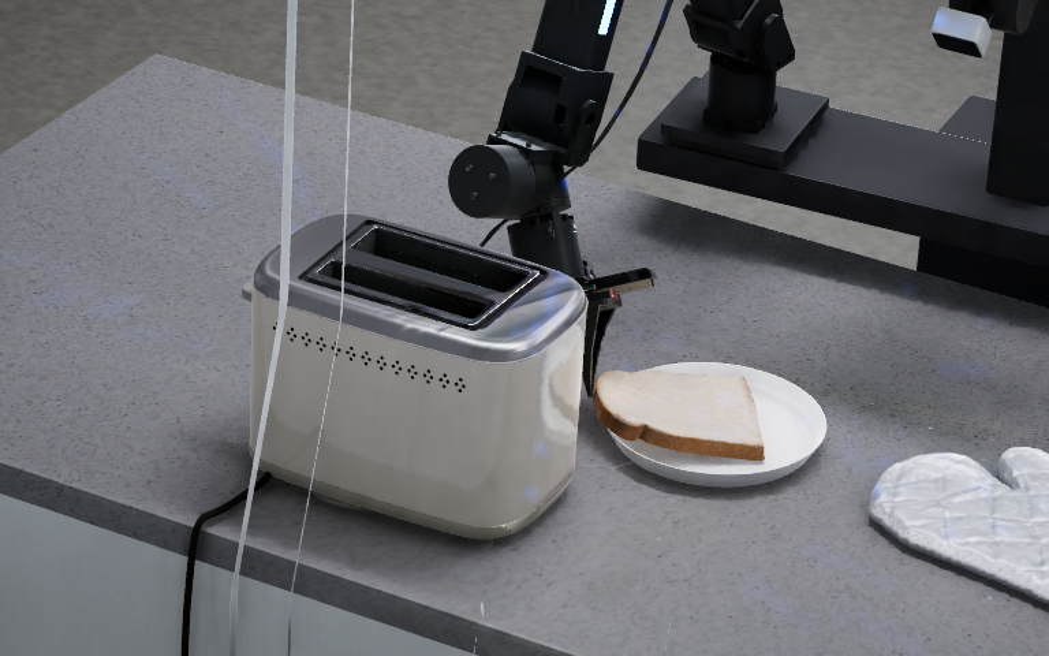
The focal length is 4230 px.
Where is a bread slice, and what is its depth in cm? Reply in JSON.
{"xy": [712, 428], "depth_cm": 351.0}
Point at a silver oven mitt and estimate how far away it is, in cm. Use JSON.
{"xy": [990, 517], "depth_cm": 342.2}
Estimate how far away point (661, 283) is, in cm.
378.4
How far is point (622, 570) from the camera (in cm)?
335.4
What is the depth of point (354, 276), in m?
3.396
